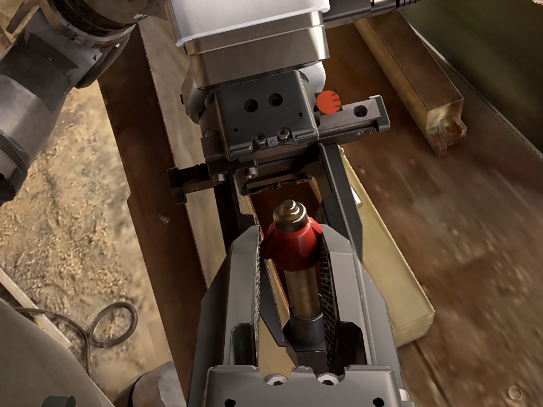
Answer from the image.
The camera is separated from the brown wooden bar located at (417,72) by 435 mm.
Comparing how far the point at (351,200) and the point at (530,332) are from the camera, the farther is the point at (530,332).
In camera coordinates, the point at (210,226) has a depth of 412 mm.
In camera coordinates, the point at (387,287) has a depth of 323 mm.
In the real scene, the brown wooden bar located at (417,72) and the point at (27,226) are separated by 1584 mm, point to point.
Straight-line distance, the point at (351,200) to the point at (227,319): 96 mm.
